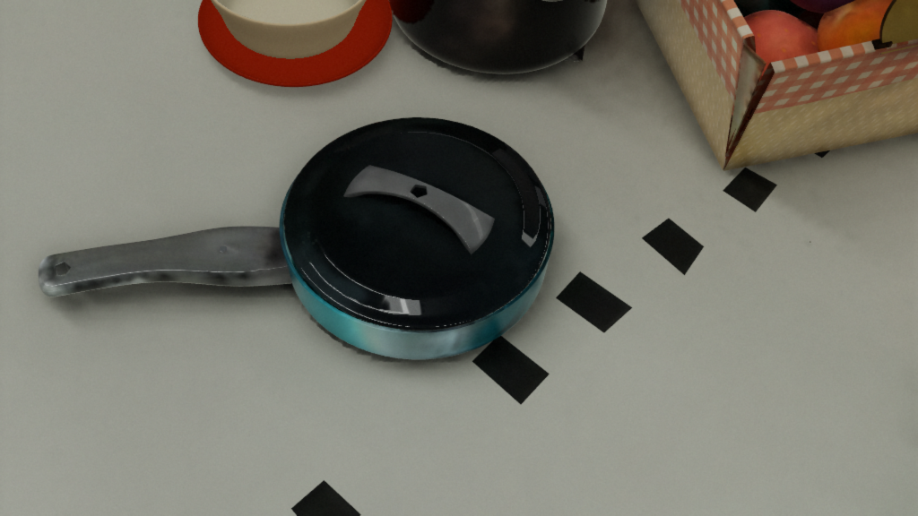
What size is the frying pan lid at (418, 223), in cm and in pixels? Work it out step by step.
Actual span ~ 11.0 cm
Edges: (284, 223), (551, 223)
Span in pixels = 551 - 284 = 267 px
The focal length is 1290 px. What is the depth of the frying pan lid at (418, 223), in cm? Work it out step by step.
Depth = focal length * actual span / span in pixels = 1290 * 11.0 / 267 = 53.1 cm
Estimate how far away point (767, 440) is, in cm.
51.1
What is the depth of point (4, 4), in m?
0.650
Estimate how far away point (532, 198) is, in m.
0.539
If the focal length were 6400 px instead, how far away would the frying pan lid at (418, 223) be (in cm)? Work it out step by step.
Depth = focal length * actual span / span in pixels = 6400 * 11.0 / 267 = 263.7 cm
